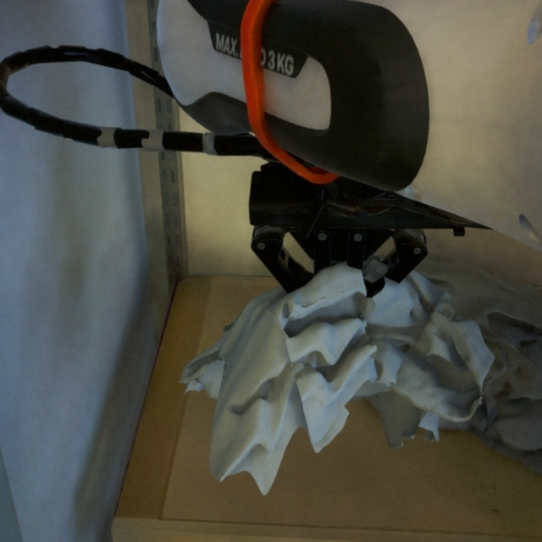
Is the light grey cloth at pixel (302,354) out past 40 centimeters from the camera? Reply YES or NO.
YES
Is the spot at (160,283) out past 200 centimeters from the camera? Reply YES or NO.
NO
Is the spot at (489,491) out past 210 centimeters from the camera? Reply YES or NO.
NO
Is the spot at (6,275) out past 90 centimeters from the camera? Reply YES or NO.
NO
Is the spot at (157,322) out past 200 centimeters from the camera? Reply YES or NO.
NO
Is the spot at (167,368) out past 50 centimeters from the camera? Reply YES or NO.
YES
I'd like the distance from the camera to the spot at (251,308). Give it in cm. Round it. Tell me briefly.
The camera is 70 centimeters from the spot at (251,308).
